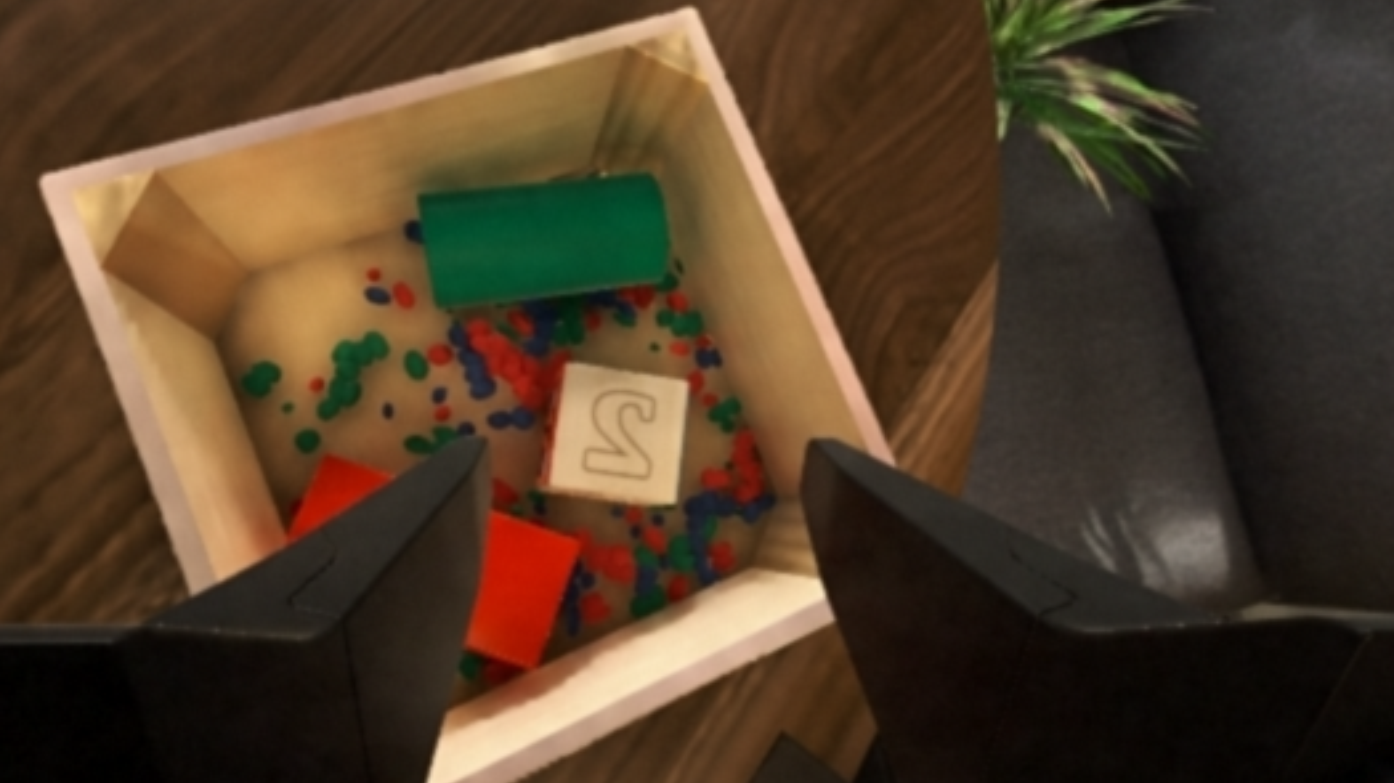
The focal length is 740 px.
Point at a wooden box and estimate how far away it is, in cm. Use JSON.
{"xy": [282, 221], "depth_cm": 17.2}
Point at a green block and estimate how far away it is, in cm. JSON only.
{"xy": [465, 264], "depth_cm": 17.5}
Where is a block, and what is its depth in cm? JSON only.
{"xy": [604, 415], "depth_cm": 17.2}
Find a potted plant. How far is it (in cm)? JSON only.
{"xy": [1007, 65], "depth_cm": 87.5}
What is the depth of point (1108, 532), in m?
0.953
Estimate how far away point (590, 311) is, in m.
0.206
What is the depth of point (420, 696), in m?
0.079
